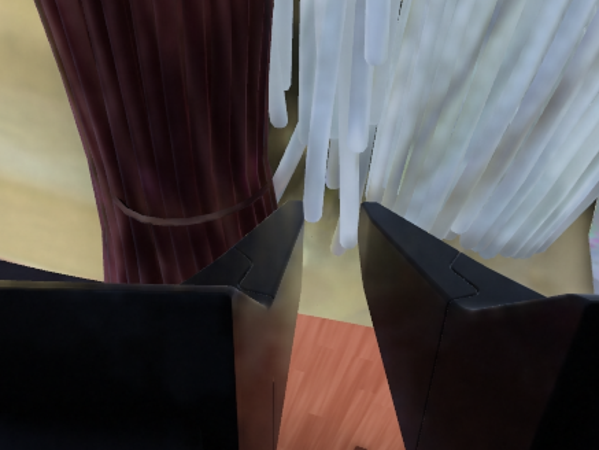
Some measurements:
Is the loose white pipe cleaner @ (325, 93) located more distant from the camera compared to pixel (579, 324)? yes
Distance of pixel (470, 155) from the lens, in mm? about 112 millimetres
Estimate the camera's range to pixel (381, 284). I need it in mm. about 89 millimetres
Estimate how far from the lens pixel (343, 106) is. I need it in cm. about 12.4 centimetres
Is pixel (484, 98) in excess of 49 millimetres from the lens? yes
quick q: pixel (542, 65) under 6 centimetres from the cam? no
